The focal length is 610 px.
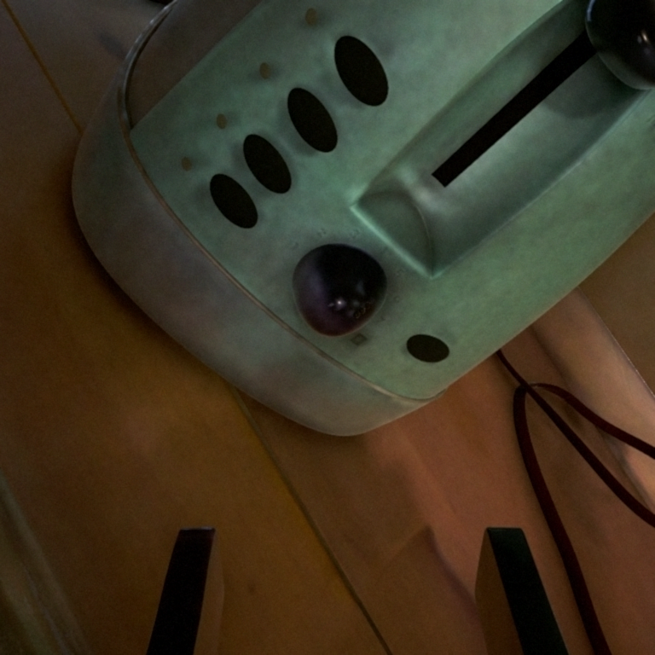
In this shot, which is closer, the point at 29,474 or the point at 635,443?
the point at 29,474

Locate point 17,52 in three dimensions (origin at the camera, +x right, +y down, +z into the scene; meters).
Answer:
(-0.112, -0.100, 0.221)

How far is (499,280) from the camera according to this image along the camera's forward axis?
165 millimetres

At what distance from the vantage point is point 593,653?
0.28 meters

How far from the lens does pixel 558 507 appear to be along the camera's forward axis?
0.34m

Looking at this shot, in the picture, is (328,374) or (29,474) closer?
(29,474)

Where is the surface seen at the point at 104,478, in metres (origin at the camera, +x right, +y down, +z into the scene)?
(-0.058, 0.039, 0.158)

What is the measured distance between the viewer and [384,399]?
0.20 meters

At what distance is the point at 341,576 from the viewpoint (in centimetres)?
19.8

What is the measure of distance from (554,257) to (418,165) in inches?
1.74

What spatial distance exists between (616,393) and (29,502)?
40.4cm

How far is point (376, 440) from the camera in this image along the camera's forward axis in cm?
25.0

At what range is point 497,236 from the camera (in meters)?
0.15

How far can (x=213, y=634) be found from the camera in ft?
0.38

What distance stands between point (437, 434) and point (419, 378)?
0.10m

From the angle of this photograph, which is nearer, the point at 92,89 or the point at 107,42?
the point at 92,89

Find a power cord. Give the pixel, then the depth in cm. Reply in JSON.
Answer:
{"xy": [532, 464], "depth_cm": 33.0}

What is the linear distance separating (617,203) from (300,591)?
0.461 ft
